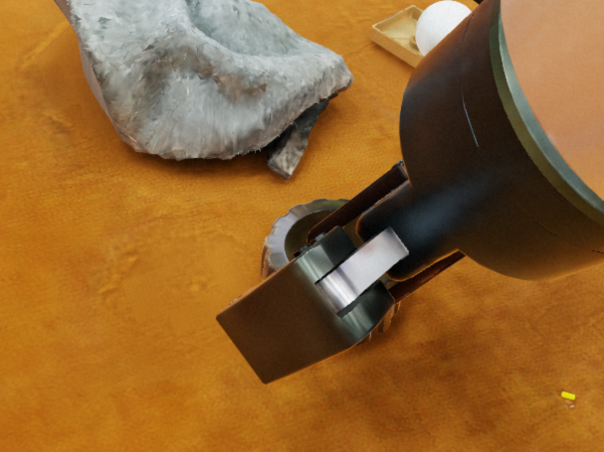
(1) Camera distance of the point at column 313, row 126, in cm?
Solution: approx. 41.3 centimeters
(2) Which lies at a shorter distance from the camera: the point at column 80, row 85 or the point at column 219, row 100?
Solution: the point at column 219, row 100
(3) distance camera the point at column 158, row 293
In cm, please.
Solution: approx. 33.6 centimeters
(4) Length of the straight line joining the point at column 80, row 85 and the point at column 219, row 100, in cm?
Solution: approx. 10.7 centimeters
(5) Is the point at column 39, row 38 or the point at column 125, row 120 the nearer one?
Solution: the point at column 125, row 120
